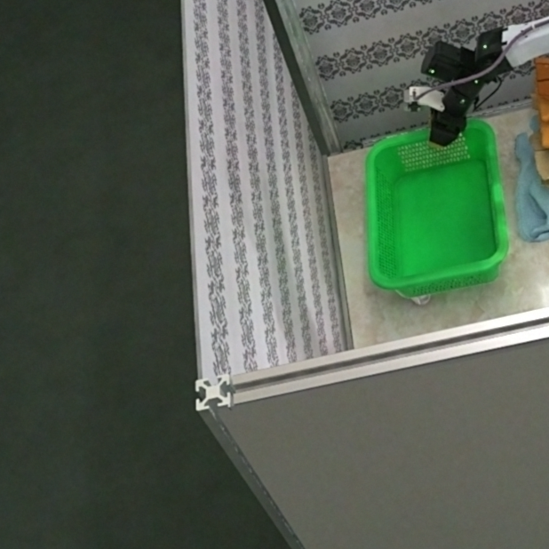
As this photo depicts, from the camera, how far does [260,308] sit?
1.363 m

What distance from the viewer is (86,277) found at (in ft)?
11.360

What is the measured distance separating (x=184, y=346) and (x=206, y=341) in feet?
7.224

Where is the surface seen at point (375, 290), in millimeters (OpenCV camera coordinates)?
(203, 31, 2136)

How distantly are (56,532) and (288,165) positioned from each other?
1.475 m

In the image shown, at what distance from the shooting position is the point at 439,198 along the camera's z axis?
2155mm

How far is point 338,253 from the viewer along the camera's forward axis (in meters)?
2.230

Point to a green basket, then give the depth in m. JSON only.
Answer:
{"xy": [449, 203], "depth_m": 2.138}

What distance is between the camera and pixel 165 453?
9.817 feet

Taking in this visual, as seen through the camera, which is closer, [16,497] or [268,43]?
[268,43]

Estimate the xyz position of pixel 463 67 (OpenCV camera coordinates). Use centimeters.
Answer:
(35.7, -39.1, 198.0)

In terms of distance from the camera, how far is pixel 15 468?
310.5cm

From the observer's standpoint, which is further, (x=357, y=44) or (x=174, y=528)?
(x=174, y=528)

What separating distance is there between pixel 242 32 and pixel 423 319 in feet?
2.197

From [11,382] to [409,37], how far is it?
68.50 inches

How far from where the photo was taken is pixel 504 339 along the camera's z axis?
0.891m

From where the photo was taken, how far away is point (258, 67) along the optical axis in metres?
1.854

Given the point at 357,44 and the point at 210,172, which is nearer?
the point at 210,172
